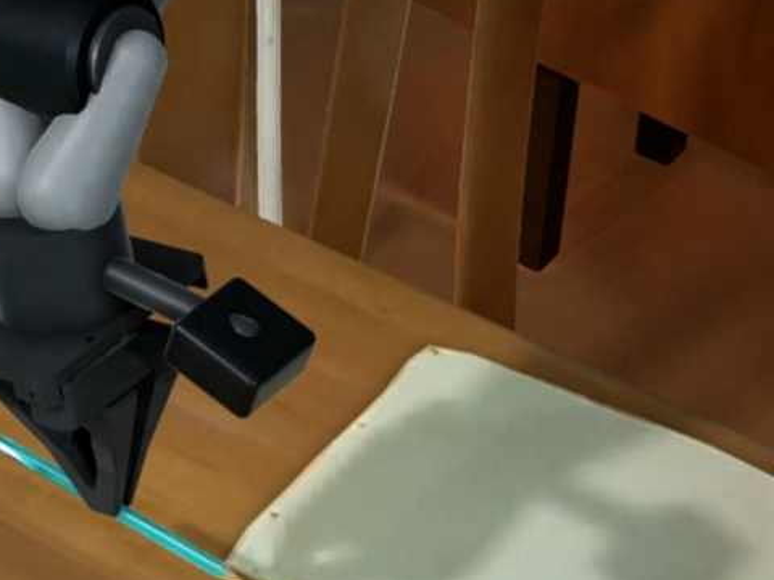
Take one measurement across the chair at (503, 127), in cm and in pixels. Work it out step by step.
Real size ≈ 3.8 cm
Edge pixels: (466, 124), (528, 130)
Size in the image = sqrt((528 - 466)^2 + (130 - 124)^2) = 62 px
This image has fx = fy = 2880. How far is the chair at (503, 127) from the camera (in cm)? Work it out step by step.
Depth = focal length * real size / size in the image = 2880 * 3.8 / 62 = 176.5 cm
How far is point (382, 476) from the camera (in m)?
1.336
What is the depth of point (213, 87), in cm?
168.3
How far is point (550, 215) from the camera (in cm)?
265.2
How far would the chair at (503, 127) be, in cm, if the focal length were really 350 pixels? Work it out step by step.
Depth = focal length * real size / size in the image = 350 * 3.8 / 62 = 21.5 cm
